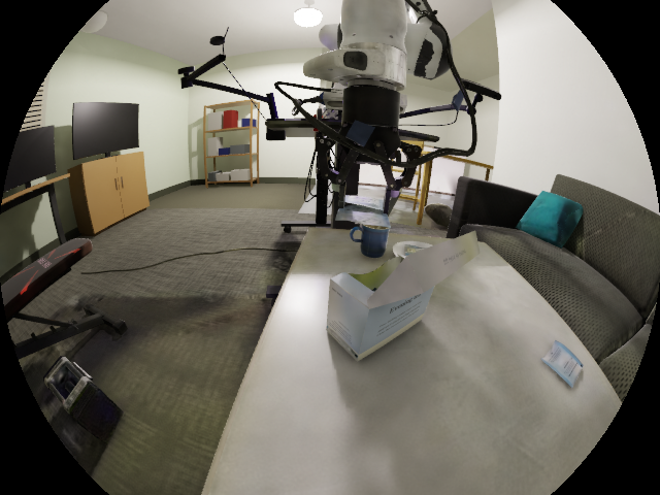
What is the depth value of the teal cushion at column 546, row 226? Tell me briefly. The distance between the lens and the teal cushion at column 546, row 226 is 0.645 m.
So how far away from us is point column 408, row 319 in this picture? Tell me briefly. Point column 408, row 319 is at a depth of 0.276 m.
what is distance of the tea packet at column 561, row 358 to the camera
Tell me briefly. The camera sees the tea packet at column 561, row 358 at a depth of 0.187 m.
Does point column 211, row 226 lie farther from the camera than the blue mug at column 371, row 248? Reply YES or NO. YES.
